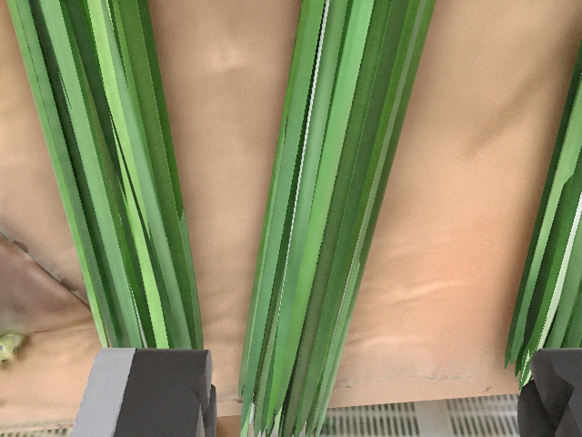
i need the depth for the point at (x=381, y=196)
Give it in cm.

Its depth is about 22.0 cm.

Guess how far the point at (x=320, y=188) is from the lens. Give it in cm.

Around 20.9 cm.

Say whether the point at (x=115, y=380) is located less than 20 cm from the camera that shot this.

Yes.

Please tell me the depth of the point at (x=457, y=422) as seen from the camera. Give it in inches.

About 40.8 in.

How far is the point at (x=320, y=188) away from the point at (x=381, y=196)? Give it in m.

My estimate is 0.024 m.

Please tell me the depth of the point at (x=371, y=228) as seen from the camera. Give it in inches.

The point at (x=371, y=228) sits about 9.0 in away.

